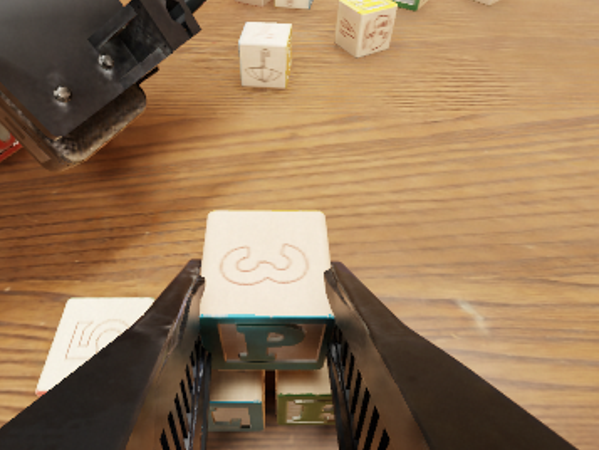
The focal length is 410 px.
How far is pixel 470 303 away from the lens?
17.1 cm

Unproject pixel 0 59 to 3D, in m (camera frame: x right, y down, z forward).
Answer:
(-0.087, -0.048, 0.112)

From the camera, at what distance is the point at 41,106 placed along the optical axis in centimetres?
11.9

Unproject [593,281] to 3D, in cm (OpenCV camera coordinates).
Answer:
(12.1, 2.4, 18.1)

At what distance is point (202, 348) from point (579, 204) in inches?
7.91

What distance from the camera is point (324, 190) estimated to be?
0.689 ft

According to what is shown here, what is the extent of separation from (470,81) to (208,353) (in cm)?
26.4

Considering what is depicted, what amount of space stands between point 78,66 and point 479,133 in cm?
21.1

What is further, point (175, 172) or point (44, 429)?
point (175, 172)

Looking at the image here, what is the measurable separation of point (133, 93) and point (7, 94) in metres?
0.04

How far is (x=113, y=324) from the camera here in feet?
0.40

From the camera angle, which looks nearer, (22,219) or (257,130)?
(22,219)

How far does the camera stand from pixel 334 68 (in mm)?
292

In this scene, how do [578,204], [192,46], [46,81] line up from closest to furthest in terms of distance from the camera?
[46,81], [578,204], [192,46]

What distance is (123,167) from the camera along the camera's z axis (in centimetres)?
21.5

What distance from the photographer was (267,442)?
0.13 m

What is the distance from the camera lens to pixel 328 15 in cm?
34.8
